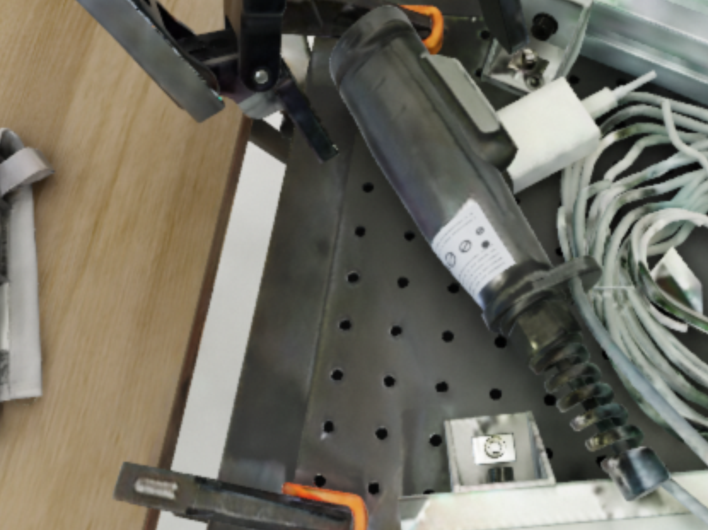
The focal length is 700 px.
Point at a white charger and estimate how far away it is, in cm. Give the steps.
Position in the image: (533, 125)
Edge pixels: (554, 80), (592, 151)
Size in the image = √((592 − 554)² + (151 − 80)²) = 81 px
Actual size ≈ 4.0 cm
Distance from the camera = focal length × actual size / size in the image = 700 × 4.0 / 81 = 34.6 cm
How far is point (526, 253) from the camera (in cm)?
28.7
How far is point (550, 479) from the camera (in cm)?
27.2
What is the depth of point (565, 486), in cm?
27.0
